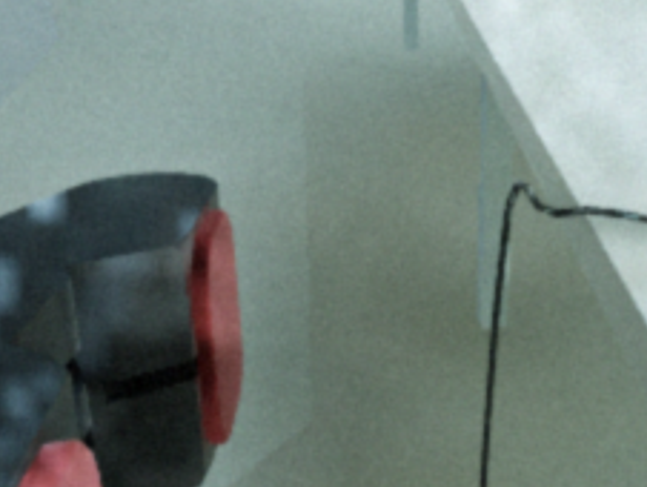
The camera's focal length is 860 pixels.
Comparing the surface at <184, 454> with the surface at <382, 250>, the nearer to the camera is the surface at <184, 454>.
Looking through the camera, the surface at <582, 64> is about 603 mm away.
Between the surface at <402, 353> and the surface at <410, 267>, the one closer to the camera is the surface at <402, 353>.
The depth at the surface at <236, 350> is 152 mm.
